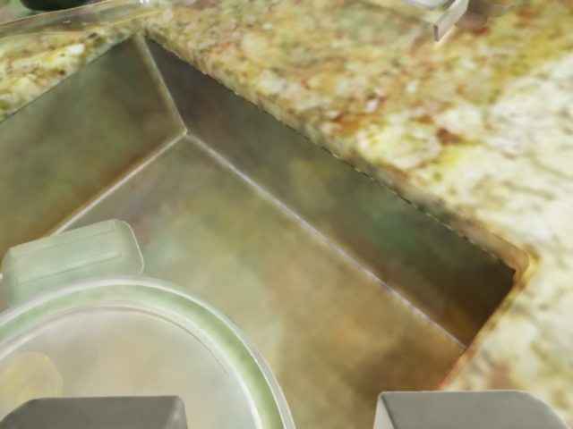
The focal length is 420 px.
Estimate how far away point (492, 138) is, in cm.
25.4
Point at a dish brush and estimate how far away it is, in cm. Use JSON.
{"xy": [129, 11], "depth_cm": 37.2}
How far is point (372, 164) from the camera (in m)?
0.264
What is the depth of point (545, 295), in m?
0.201
